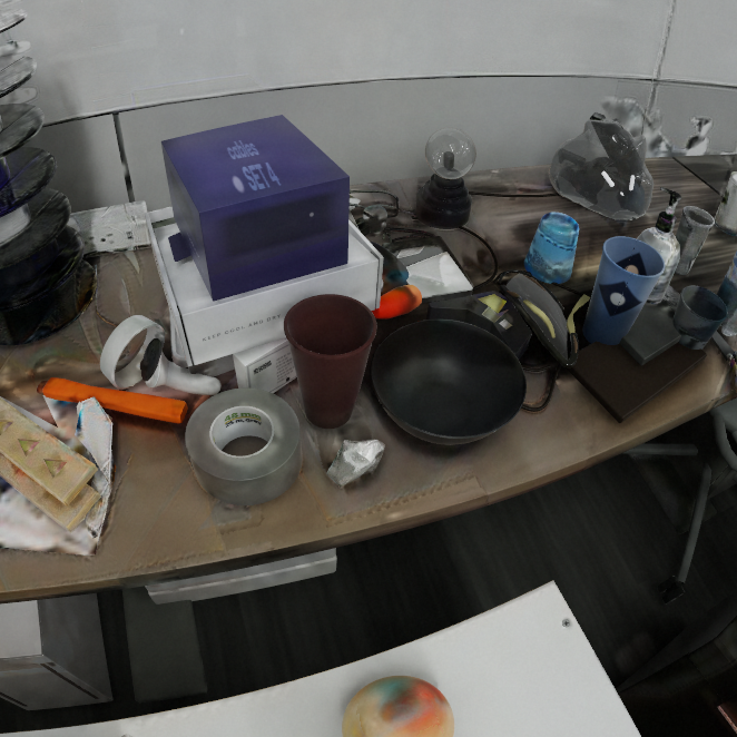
1. checking depth order, the blue cup located at (x=635, y=261) or pixel (x=452, y=118) nearer the camera? Answer in a sentence.
Checking the blue cup located at (x=635, y=261) against pixel (x=452, y=118), the one with less depth is the blue cup located at (x=635, y=261).
2. Quick sanity check: the purple box located at (x=266, y=202) more than 29 centimeters out from the camera?
yep
3. So how far away from us is the round black container located at (x=451, y=401) in this picture? Answer in a sentence.
In camera coordinates, the round black container located at (x=451, y=401) has a depth of 67.5 centimeters.
4. Quick one: depth of pixel (x=148, y=735)? Answer in a sentence.
From where the picture was taken, pixel (x=148, y=735) is about 34.5 centimeters away.
5. What's the straight distance from the purple box located at (x=266, y=202) over to the round black container located at (x=451, y=401)? Answer in a sentence.
The purple box located at (x=266, y=202) and the round black container located at (x=451, y=401) are 31.5 centimeters apart.
6. How far from the camera would you say pixel (x=77, y=734) is? Answer in a sentence.
From where the picture was taken, pixel (x=77, y=734) is about 33.5 centimeters away.
